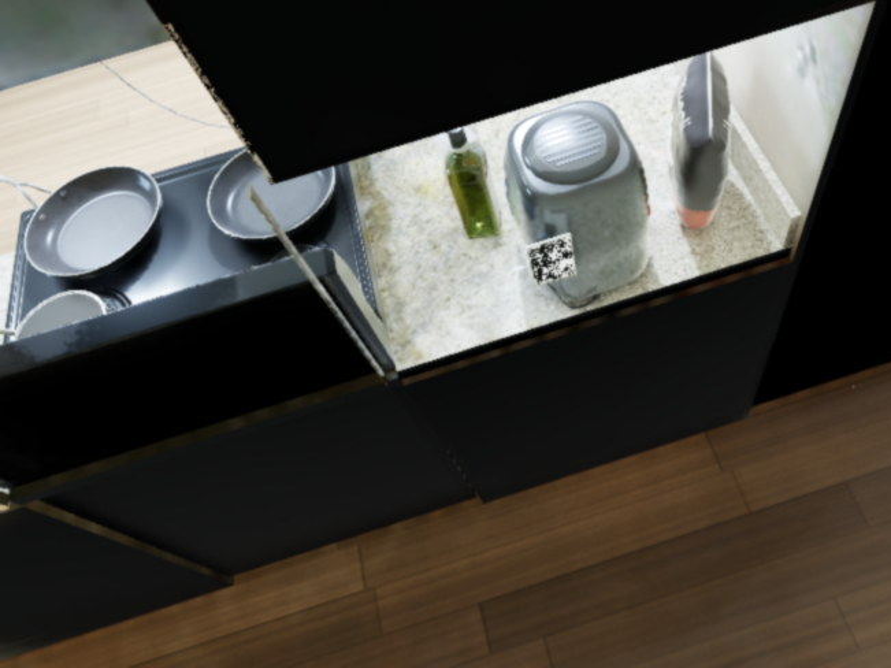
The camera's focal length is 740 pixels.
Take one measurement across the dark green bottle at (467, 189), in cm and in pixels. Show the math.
Real size ≈ 8.7 cm
Opposite edges: (452, 194), (493, 183)
Apparent size = √((493 − 452)² + (194 − 183)²) = 42 px
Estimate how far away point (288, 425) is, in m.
1.491
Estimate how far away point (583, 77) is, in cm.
91.7
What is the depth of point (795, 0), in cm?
91.1
